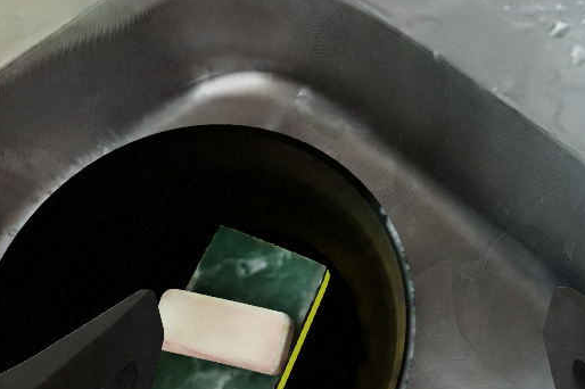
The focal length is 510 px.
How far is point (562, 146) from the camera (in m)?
0.257
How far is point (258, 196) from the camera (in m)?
0.318
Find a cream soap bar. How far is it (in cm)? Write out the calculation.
Location: (221, 339)
Endpoints: (216, 361), (230, 300)
Size in pixels = sqrt((230 - 216)**2 + (361 - 300)**2) = 63 px
Physical size ~ 3.2 cm
Depth = focal length * physical size / size in pixels = 510 * 3.2 / 63 = 25.9 cm
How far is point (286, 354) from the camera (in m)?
0.278
